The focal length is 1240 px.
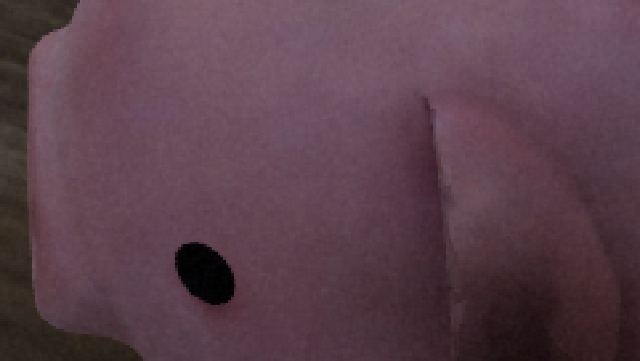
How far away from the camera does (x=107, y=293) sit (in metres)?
0.161

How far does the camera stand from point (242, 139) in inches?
5.49

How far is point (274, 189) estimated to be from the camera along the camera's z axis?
5.41 inches

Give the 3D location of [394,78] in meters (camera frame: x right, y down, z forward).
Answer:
(0.008, -0.011, 0.134)

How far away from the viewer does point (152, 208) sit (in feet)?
0.482

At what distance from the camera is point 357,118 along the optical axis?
13.5 cm

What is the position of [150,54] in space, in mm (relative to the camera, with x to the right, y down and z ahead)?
(-19, -14, 148)

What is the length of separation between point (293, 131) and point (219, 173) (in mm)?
10

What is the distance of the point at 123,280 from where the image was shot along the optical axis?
0.155m

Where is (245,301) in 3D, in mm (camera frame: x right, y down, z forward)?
(-8, 14, 142)

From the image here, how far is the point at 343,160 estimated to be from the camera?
135 millimetres

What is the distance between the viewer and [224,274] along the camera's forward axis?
0.142m

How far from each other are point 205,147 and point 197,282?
0.052ft

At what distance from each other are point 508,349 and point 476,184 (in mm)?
16

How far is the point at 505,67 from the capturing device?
13.3 centimetres
